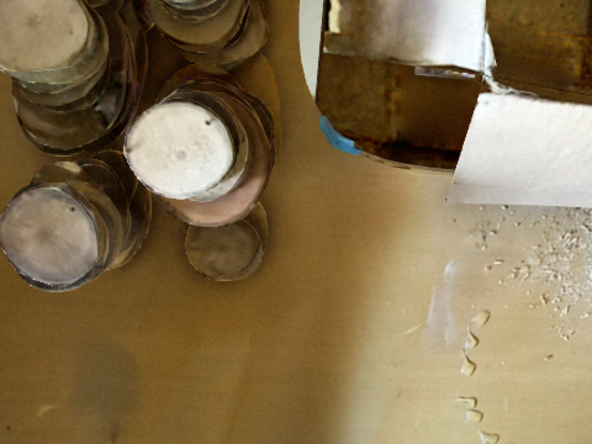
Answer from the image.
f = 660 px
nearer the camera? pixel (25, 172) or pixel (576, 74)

pixel (25, 172)

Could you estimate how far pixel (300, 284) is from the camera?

16.2 in

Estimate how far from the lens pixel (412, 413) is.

17.3 in

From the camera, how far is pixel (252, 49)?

14.5 in

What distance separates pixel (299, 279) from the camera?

16.2 in

